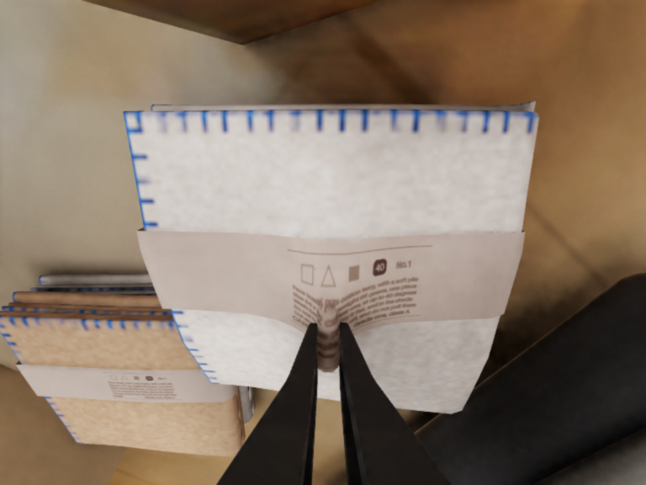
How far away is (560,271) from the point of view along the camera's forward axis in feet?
0.871

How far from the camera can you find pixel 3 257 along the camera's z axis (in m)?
0.272

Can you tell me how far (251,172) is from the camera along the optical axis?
0.127 meters

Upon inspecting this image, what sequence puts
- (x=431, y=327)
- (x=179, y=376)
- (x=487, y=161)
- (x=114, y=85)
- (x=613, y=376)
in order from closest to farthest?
(x=487, y=161), (x=431, y=327), (x=613, y=376), (x=114, y=85), (x=179, y=376)

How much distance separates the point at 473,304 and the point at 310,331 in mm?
79

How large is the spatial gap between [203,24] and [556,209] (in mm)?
261

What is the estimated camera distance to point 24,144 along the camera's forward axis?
0.734 feet

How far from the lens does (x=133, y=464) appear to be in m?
0.437

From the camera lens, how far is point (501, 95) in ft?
0.661

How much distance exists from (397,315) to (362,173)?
67 millimetres

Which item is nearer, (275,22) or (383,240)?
(383,240)

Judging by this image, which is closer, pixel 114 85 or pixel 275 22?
pixel 275 22

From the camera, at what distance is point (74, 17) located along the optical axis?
186mm

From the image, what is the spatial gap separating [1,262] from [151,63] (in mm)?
232

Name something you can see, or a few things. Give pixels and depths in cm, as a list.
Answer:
- folded white cloth [227, 238]: 13.5 cm

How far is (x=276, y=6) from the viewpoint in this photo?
0.399ft

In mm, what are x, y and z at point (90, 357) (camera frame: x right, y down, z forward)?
(-184, 91, 246)

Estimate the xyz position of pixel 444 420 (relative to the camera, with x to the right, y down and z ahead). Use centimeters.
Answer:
(10.2, 14.9, 26.0)
